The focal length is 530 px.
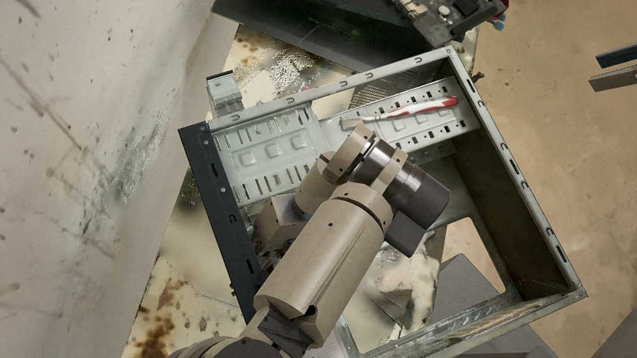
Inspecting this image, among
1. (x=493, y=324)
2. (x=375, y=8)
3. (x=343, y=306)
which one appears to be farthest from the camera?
(x=375, y=8)

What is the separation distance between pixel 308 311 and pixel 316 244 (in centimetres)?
5.7

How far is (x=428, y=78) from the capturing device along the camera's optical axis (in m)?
0.857

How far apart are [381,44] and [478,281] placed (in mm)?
736

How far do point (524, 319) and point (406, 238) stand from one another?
250 mm

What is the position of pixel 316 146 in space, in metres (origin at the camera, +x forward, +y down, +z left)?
(0.714, -0.044, 0.003)

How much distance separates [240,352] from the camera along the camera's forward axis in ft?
1.300

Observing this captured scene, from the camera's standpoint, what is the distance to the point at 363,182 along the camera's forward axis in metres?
0.520

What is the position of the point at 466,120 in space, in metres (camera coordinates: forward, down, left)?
(0.775, -0.086, -0.218)

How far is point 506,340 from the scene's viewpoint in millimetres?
1339

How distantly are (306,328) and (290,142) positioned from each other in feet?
1.108

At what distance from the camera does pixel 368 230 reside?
1.526ft

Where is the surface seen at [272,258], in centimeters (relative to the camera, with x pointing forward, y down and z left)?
(73.6, 11.2, 6.5)

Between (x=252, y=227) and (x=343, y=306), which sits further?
(x=252, y=227)

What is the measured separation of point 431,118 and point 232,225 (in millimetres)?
329

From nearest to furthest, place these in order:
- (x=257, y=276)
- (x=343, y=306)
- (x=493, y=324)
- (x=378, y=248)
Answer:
(x=343, y=306), (x=378, y=248), (x=257, y=276), (x=493, y=324)

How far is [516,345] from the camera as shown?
133.8cm

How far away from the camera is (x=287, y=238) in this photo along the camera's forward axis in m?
0.666

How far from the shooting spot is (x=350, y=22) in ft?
3.128

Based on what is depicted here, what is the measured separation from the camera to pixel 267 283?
0.433 m

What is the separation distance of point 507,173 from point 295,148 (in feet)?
0.996

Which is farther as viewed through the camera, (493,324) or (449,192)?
(493,324)

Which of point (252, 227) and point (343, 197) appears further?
point (252, 227)
